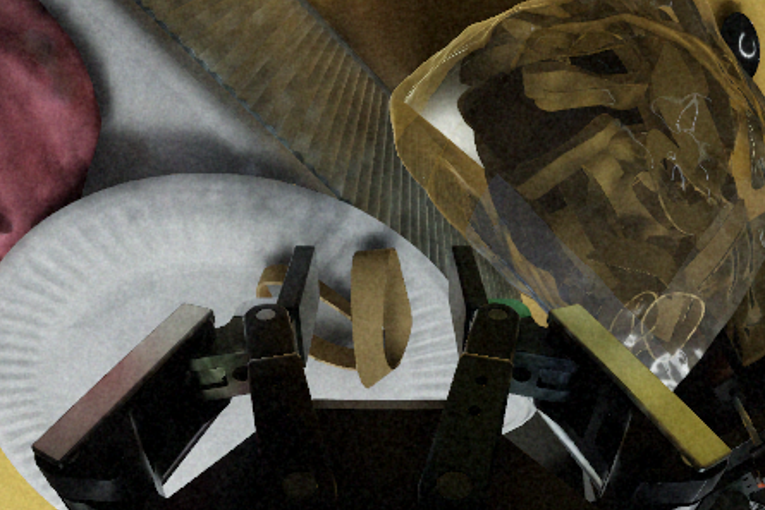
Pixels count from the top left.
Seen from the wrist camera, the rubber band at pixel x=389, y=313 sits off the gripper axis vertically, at 2.3 centimetres down.
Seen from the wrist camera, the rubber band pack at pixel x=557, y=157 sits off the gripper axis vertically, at 3.4 centimetres up.
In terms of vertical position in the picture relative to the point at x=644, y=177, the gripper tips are further down.
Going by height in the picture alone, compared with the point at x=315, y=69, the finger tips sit lower.
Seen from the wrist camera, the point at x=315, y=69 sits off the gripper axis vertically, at 5.5 centimetres up.
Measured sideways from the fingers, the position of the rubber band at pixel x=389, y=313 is 0.2 centimetres right.
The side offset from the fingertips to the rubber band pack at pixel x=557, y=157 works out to 6.3 centimetres right.
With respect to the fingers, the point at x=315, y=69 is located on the left.
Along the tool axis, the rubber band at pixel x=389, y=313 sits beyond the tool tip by 0.7 centimetres.
